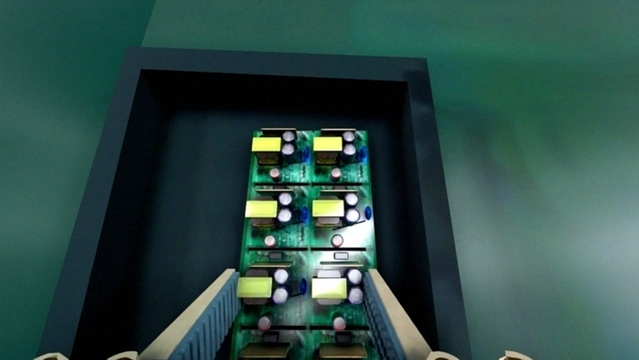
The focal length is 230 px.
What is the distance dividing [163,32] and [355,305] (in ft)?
0.883

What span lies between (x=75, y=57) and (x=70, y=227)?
15.1 cm

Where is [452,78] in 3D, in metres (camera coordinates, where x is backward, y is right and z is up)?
(-0.194, 0.110, 0.084)

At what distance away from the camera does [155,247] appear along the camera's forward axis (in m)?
0.146

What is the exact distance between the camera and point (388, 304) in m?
0.090

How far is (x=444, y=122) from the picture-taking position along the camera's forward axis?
18.0 centimetres

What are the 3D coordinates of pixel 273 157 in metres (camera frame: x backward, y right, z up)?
(-0.140, -0.028, 0.014)

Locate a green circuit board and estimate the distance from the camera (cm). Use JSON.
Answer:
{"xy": [334, 207], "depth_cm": 12.7}

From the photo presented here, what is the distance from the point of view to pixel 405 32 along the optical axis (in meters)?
0.211

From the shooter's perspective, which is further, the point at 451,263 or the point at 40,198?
the point at 40,198

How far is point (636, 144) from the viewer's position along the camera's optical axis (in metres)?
0.174

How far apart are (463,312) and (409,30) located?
0.223 m

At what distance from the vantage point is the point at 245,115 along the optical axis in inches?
7.00

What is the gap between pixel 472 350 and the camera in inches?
5.18

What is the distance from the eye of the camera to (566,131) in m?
0.177

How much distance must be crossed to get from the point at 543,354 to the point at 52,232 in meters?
0.307

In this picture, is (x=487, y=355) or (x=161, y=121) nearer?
(x=487, y=355)

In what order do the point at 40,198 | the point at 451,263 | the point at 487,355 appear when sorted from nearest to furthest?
the point at 451,263
the point at 487,355
the point at 40,198
